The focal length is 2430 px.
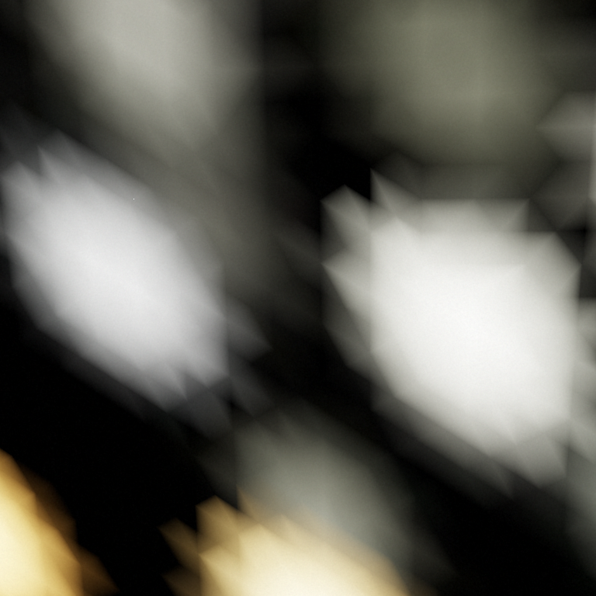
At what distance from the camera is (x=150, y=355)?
4.541 ft

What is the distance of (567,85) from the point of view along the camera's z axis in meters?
1.127

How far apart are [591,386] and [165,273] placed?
253 mm

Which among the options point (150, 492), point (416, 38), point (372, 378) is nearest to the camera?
point (416, 38)

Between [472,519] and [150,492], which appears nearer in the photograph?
[472,519]

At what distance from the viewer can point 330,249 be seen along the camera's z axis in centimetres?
126.4

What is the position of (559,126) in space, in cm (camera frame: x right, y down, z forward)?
(12.3, -8.1, 114.3)

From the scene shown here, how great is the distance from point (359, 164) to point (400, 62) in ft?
0.236

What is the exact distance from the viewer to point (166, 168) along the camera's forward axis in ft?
4.225

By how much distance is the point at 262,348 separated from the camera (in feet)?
4.378

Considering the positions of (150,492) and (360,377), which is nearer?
(360,377)

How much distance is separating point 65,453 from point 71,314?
0.384ft

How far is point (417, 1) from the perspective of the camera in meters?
1.140

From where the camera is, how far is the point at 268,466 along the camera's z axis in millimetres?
1391

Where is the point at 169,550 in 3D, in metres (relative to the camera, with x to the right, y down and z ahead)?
(-0.078, 0.154, 1.483)

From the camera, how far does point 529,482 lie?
4.247 ft

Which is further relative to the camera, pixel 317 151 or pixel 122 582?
pixel 122 582

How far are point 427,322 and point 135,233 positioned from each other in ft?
0.581

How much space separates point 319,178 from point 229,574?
0.328m

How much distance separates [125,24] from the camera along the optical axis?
1.241m

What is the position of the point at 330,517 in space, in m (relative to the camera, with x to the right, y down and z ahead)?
(0.019, 0.126, 1.391)

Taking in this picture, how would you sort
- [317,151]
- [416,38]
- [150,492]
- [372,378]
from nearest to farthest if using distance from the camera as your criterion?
[416,38] → [317,151] → [372,378] → [150,492]

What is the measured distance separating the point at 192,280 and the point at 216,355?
0.051m
